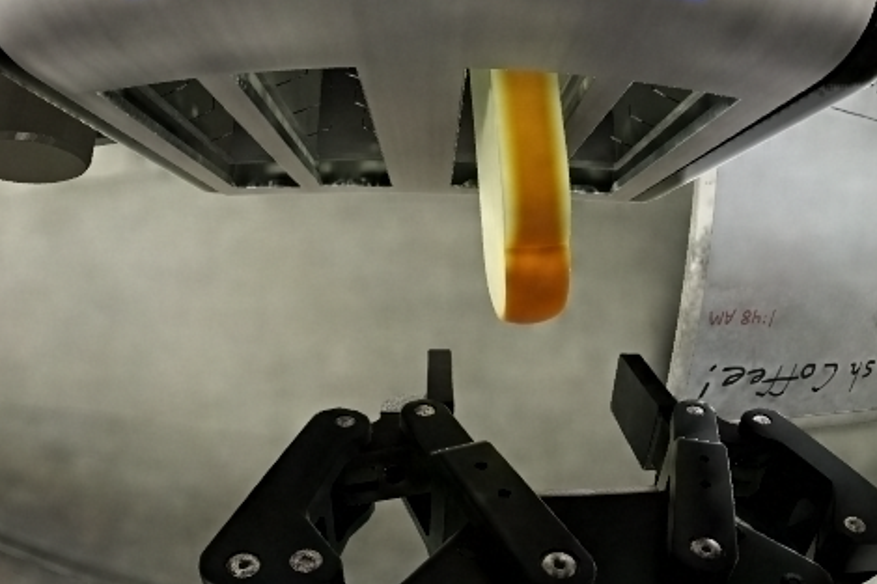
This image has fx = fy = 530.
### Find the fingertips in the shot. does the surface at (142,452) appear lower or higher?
lower

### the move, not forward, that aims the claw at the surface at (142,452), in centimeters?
left 27.5, down 15.8

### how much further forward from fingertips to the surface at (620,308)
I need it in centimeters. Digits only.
19.0

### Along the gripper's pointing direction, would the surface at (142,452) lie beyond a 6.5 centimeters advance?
yes

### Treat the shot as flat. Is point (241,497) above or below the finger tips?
below

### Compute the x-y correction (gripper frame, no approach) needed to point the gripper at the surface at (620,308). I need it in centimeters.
right 9.8, down 4.2

